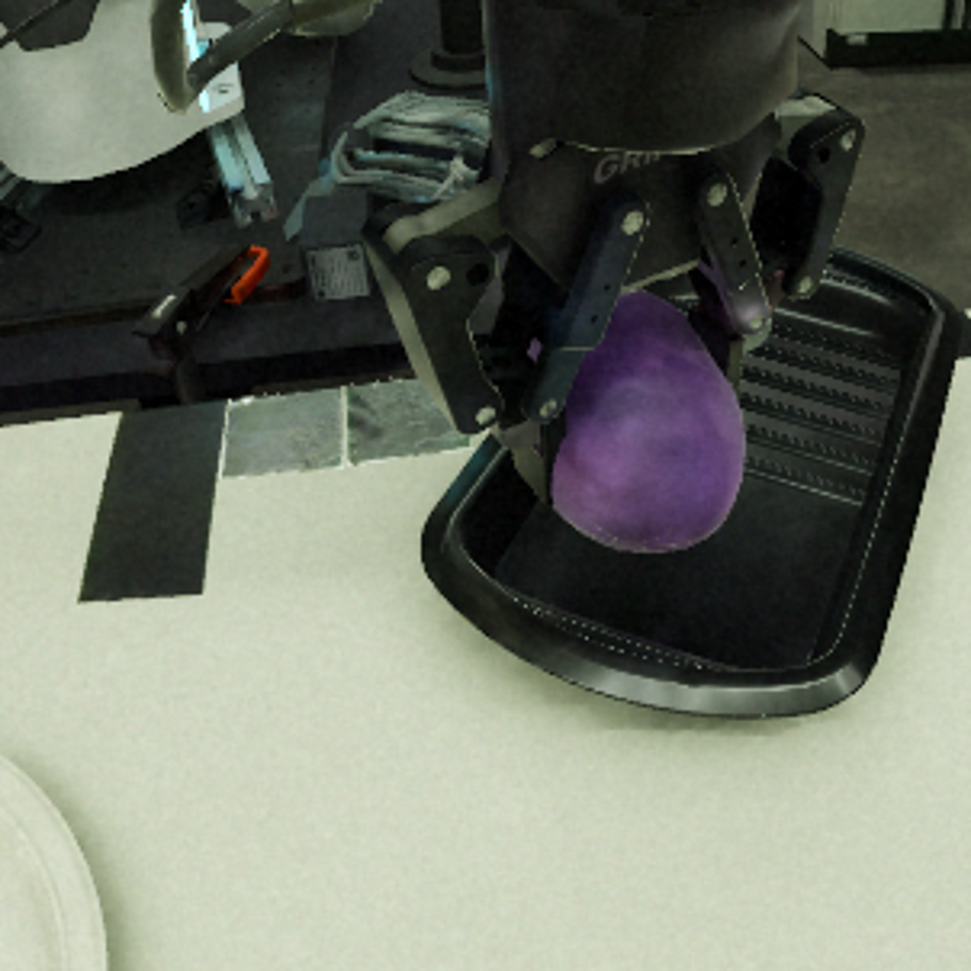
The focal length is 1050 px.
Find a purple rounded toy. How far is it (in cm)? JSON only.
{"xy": [628, 464], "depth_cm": 28.3}
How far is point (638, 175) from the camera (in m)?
0.25
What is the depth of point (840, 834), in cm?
28.5
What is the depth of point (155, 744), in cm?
31.1
